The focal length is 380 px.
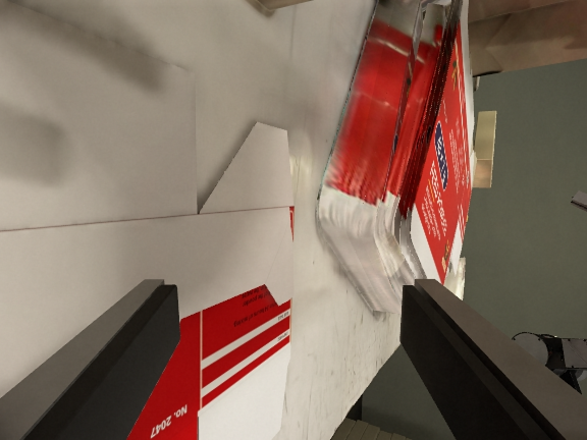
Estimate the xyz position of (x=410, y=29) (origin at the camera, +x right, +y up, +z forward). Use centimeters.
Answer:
(10.5, 17.4, 35.3)

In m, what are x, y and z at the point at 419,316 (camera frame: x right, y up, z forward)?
(0.022, -0.017, 0.067)

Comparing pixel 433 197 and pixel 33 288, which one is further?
pixel 433 197

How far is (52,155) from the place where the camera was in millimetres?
106

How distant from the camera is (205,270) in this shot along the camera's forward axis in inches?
6.57

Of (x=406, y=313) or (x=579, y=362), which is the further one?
(x=579, y=362)

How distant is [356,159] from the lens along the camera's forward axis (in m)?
0.302

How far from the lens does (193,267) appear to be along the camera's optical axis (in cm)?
16.0

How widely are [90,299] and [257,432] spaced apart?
0.149m

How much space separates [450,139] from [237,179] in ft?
0.884

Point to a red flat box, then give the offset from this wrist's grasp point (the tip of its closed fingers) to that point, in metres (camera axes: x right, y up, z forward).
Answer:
(454, 165), offset (0.172, 0.077, 0.339)

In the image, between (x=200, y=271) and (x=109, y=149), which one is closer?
(x=109, y=149)

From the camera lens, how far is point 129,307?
0.209 ft

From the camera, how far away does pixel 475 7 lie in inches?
16.68

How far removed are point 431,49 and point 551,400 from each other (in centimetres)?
36.4

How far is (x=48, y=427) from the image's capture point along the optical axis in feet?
0.121

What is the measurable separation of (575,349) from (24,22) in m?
0.686

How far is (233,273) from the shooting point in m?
0.186
